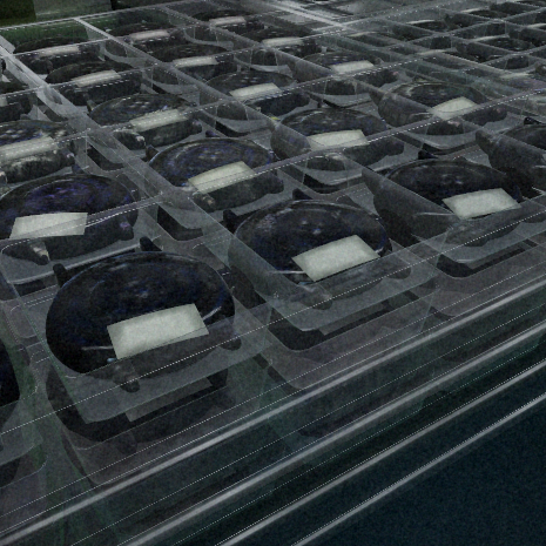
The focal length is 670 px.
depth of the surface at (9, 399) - 140 millimetres
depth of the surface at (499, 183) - 206 millimetres
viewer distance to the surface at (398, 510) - 1063 millimetres
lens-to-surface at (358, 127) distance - 247 millimetres
